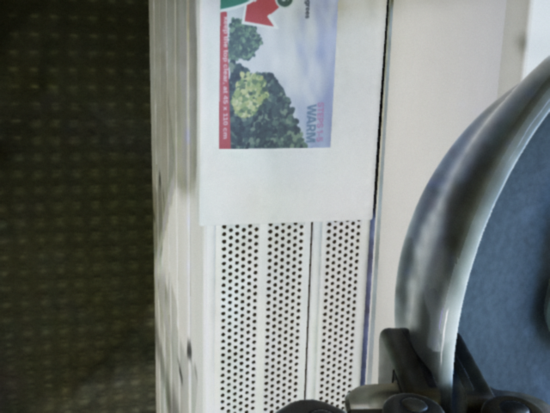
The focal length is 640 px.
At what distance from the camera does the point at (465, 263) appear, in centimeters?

13.3 cm

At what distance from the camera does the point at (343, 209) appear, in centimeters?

43.9 cm

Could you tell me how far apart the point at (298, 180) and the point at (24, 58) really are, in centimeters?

65.5 cm

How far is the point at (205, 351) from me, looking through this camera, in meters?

0.437 m

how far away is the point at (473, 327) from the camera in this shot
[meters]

0.196 m

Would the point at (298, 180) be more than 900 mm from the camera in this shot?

No

